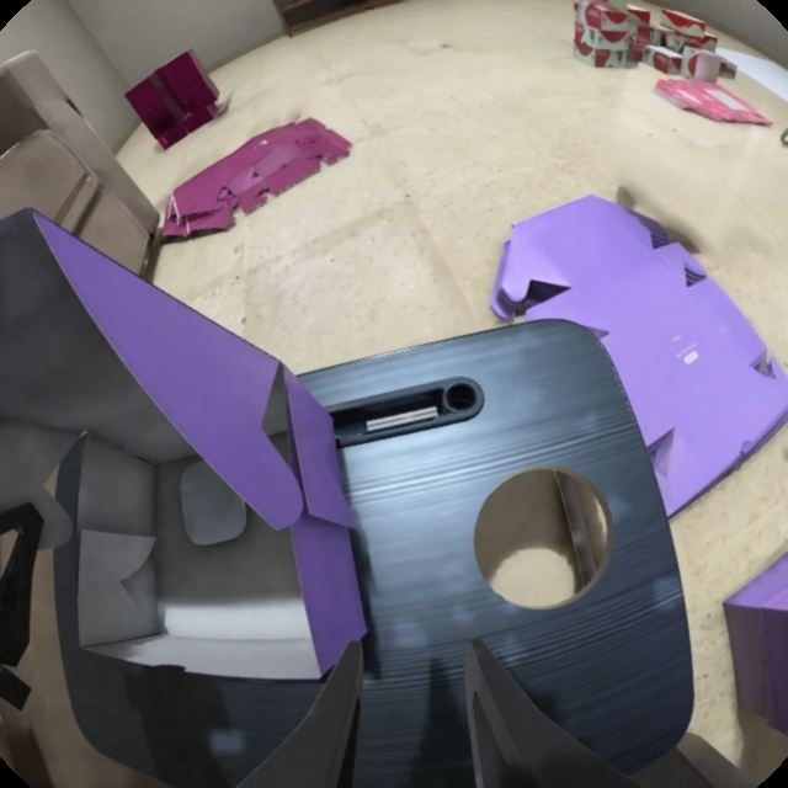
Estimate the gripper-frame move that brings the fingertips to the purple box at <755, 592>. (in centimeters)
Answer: Roughly 38.6 cm to the right, 17.7 cm down and 8.6 cm forward.
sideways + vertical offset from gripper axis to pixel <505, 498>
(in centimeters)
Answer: In the tool frame, pointing the fingers straight at pixel <505, 498> calls for a shift of 11.6 cm to the right and 12.5 cm down.
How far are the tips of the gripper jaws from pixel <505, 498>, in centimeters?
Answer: Approximately 31.9 cm.
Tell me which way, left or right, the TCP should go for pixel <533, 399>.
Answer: Should be right.
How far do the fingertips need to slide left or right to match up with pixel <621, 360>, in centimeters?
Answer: Probably 25.7 cm to the right.
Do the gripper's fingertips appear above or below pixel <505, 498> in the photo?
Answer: In the photo, the gripper's fingertips are below pixel <505, 498>.
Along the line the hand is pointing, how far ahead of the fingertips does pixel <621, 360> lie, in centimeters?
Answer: 30.5 cm more.
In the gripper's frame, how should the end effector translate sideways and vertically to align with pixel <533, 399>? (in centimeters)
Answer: Aligning the claw with pixel <533, 399> in the end effector's frame takes 8.5 cm to the right and 2.4 cm up.
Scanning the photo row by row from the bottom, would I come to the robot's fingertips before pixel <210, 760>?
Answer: No.
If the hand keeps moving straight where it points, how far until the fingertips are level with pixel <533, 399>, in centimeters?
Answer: I'd say 15.7 cm.
